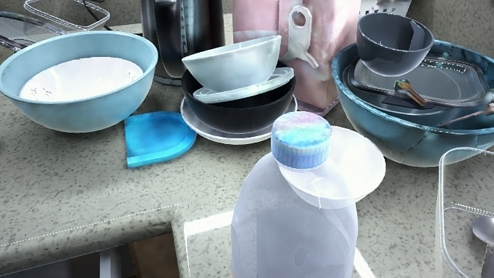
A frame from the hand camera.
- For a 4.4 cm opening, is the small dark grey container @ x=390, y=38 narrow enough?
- Nope
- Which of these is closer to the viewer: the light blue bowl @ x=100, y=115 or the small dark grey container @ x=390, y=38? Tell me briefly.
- Going with the light blue bowl.
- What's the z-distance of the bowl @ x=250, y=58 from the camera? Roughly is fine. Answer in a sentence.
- I'd say 53 cm.
